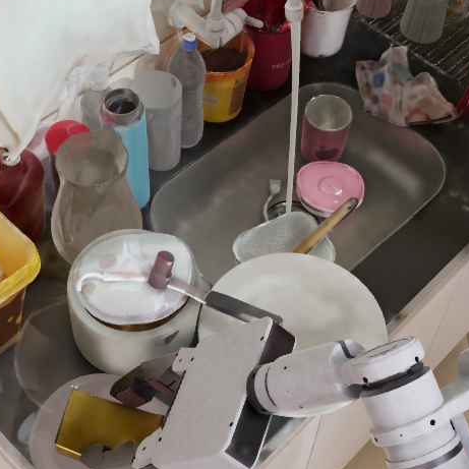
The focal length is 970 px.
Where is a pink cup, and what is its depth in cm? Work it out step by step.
Position in the image: (326, 112)
Edge pixels: (324, 160), (330, 94)
Size in pixels = sqrt((330 - 324)^2 + (160 - 94)^2) = 66 px
True size: about 11.3 cm
Distance from the camera = focal length * true size / size in pixels = 970 * 11.3 / 66 = 166.1 cm
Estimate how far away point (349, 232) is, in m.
1.604
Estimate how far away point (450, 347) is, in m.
2.139
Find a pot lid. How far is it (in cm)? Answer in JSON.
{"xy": [109, 299], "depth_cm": 121.7}
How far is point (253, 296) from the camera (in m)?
1.358
